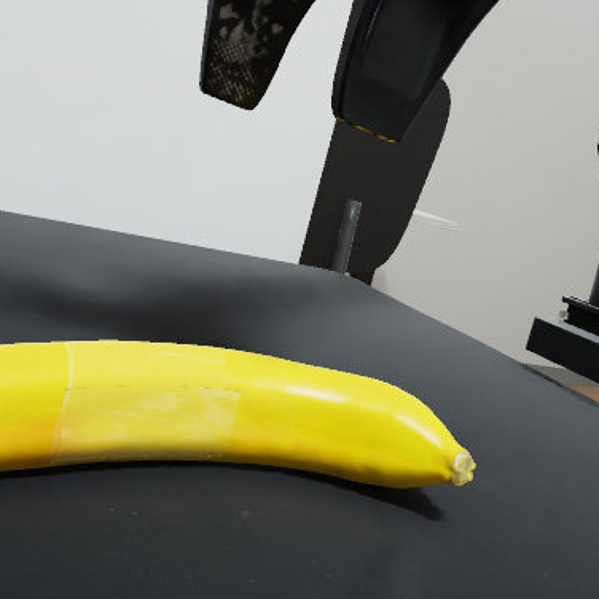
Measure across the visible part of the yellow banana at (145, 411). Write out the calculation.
Actual size ≈ 3.6 cm
Opposite edges: (144, 460), (147, 342)
Apparent size = √((147 − 144)² + (460 − 342)²) = 118 px
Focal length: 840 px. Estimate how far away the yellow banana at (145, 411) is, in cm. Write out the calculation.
Depth = focal length × actual size ÷ apparent size = 840 × 3.6 ÷ 118 = 25.6 cm
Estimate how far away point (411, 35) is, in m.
0.232
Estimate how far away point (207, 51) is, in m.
0.313
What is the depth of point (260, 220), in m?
0.764
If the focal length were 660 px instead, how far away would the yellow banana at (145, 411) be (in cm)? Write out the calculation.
Depth = focal length × actual size ÷ apparent size = 660 × 3.6 ÷ 118 = 20.1 cm
